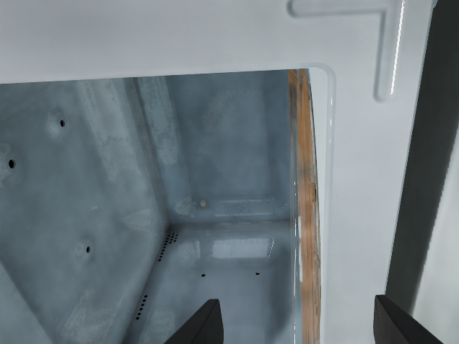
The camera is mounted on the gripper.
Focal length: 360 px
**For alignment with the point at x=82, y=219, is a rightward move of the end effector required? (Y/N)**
N

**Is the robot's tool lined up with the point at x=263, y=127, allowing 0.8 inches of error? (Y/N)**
N

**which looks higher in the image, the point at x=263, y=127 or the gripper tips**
the point at x=263, y=127

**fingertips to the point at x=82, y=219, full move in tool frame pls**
18.8 centimeters to the left / 8.7 centimeters down / 19.7 centimeters forward

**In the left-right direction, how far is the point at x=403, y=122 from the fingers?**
3.5 centimeters to the right

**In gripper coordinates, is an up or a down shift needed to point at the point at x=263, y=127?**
down

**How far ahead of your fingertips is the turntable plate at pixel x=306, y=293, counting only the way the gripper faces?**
about 1.5 centimeters

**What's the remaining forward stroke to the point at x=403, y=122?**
about 3.7 centimeters

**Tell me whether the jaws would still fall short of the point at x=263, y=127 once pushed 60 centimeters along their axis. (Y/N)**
N

